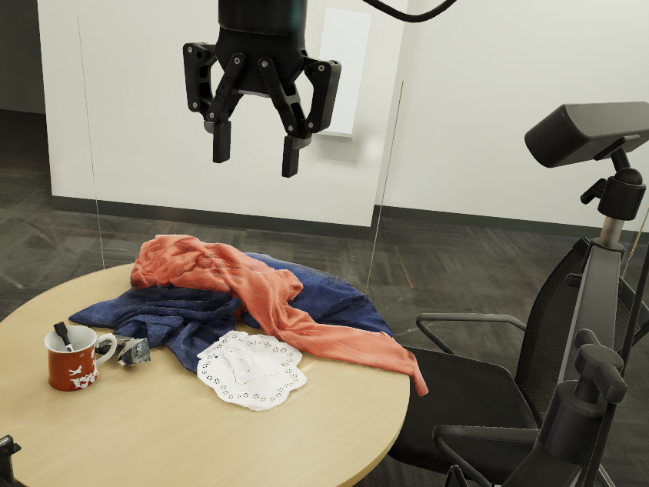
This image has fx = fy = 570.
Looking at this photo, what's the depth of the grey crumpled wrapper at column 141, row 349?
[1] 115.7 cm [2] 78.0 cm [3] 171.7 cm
[1] 115.7 cm
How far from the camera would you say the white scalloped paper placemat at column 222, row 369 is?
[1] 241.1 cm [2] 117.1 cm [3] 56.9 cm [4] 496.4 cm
[2] 117.1 cm
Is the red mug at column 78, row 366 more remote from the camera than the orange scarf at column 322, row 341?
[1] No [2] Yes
[1] No
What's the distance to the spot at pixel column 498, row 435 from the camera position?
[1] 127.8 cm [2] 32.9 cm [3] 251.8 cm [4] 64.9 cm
[1] 127.8 cm
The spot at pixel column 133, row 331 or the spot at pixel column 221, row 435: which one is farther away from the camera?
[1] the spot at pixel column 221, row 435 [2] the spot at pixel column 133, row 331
[2] the spot at pixel column 133, row 331
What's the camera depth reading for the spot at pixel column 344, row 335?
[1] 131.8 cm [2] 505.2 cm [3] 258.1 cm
[1] 131.8 cm
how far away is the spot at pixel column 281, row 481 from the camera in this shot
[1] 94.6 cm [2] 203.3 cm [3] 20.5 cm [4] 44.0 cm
[1] 94.6 cm
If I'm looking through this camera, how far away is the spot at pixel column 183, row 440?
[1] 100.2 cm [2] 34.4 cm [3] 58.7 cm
[1] 100.2 cm
